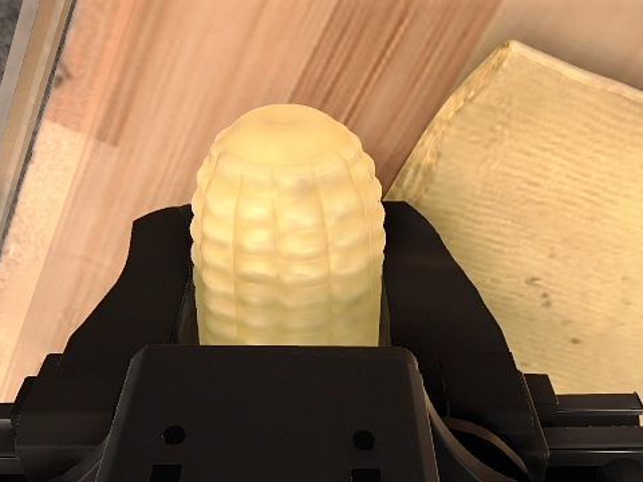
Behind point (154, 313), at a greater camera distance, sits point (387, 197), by 6.8 centimeters.
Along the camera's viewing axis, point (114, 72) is 17.4 centimeters out.
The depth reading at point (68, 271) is 20.1 centimeters.
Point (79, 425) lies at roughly 10.2 centimeters from the camera.
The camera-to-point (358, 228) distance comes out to 12.3 centimeters.
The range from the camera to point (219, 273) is 12.6 centimeters.
